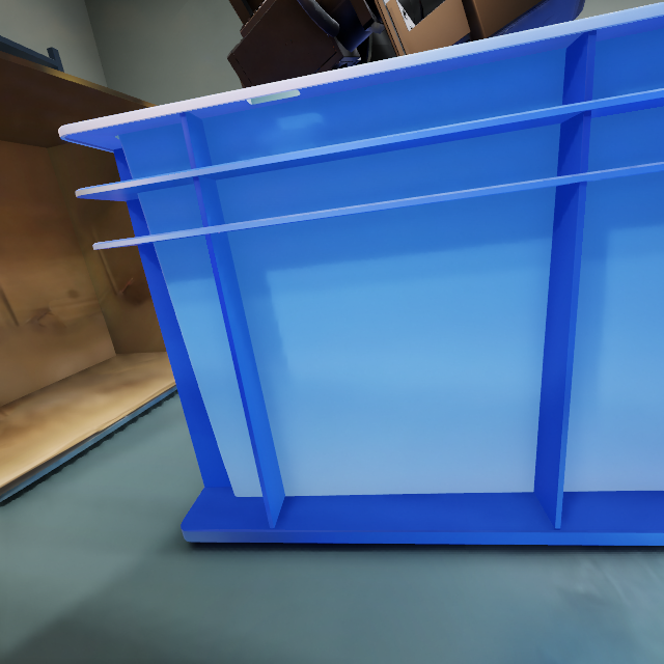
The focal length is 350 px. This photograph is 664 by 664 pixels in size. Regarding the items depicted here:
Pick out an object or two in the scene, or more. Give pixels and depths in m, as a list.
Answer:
- blue plastic bin (394, 326): 0.169 m

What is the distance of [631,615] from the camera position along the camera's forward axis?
14.4cm

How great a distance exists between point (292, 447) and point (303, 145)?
0.153 metres

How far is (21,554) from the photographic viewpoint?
0.705ft

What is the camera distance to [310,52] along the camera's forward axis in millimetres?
202

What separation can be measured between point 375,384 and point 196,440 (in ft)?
0.395

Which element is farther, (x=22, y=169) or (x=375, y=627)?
(x=22, y=169)

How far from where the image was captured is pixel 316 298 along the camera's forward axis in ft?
0.553

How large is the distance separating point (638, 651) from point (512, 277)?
0.150 metres

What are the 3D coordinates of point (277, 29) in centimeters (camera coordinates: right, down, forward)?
(-3.1, -17.2, 20.0)

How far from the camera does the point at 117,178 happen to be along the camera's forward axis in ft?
1.641

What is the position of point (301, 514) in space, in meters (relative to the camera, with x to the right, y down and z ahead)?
(-0.017, 0.103, 0.199)

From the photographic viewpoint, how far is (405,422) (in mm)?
187

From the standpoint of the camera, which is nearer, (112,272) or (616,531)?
(616,531)

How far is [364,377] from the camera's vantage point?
180 mm

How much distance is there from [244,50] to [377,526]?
28.2 cm

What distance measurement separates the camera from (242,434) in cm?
20.1

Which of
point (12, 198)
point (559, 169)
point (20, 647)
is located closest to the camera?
point (559, 169)
